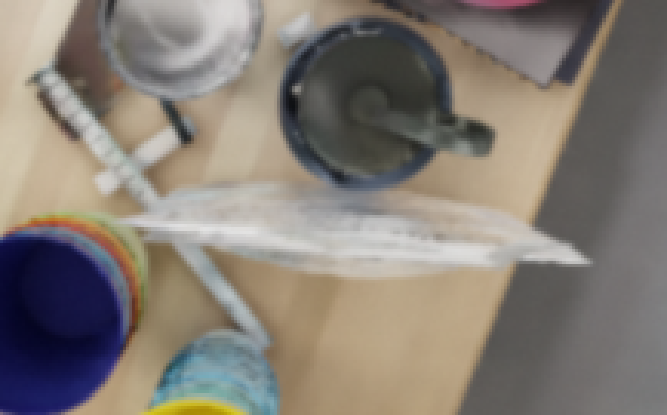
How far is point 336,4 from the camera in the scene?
1.046 meters

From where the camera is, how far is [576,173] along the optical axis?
208.8 cm

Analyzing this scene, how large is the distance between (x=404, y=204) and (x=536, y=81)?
114mm

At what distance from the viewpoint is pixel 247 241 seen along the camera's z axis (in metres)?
0.793

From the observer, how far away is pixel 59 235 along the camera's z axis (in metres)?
0.819

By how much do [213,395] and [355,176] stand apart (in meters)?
0.136

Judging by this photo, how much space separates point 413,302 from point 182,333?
5.73 inches

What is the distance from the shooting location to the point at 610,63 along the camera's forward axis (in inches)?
81.68

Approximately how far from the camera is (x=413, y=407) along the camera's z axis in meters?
1.068

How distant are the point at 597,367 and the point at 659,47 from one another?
398 mm

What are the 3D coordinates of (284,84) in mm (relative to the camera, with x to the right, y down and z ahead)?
(-25, -64, 874)

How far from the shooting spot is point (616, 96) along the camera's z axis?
2079 millimetres

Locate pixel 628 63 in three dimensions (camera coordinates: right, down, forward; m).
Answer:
(0.357, -0.175, 2.075)

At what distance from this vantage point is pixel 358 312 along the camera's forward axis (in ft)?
3.486
